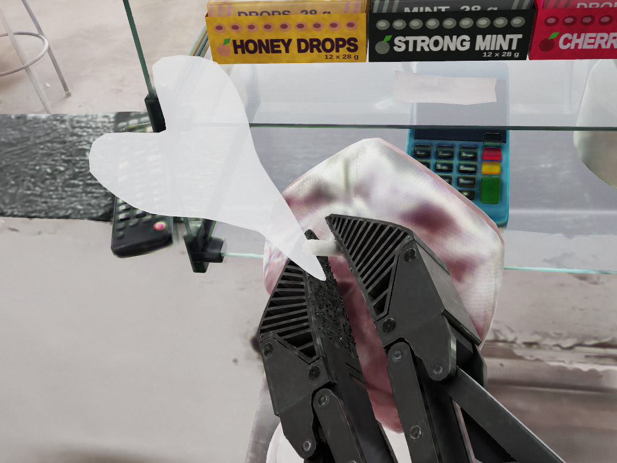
Prompt: Estimate the camera's range to the small paper slip @ <430, 88>. A rough figure will do. Say it as you would aloud.
Response: fifteen inches

Prompt: Between pixel <466, 83> and pixel <405, 410>, which is at greater depth?
Response: pixel <466, 83>

Prompt: What distance is pixel <608, 167> from the camera at? A rough figure will do. Say it as you would aloud.
Response: nineteen inches

Prompt: In this picture, how far from the camera is pixel <60, 211>? A rough figure will do. Say it as you would aloud.
Response: twenty-one inches

Prompt: which is deeper pixel <262, 43> or pixel <394, 396>
Response: pixel <262, 43>

Prompt: How far is pixel <262, 43> located from the small paper slip @ <430, 88>? A rough figure will do. Say it as you would aloud.
Response: five inches

